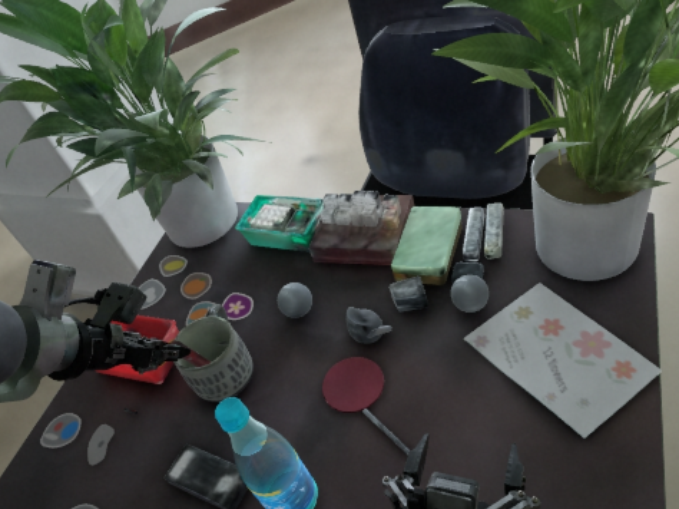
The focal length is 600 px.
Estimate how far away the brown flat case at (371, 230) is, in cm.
108.4
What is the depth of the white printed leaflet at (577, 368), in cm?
80.5
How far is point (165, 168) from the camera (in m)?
1.085
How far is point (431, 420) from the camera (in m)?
0.796
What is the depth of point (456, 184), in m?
1.383
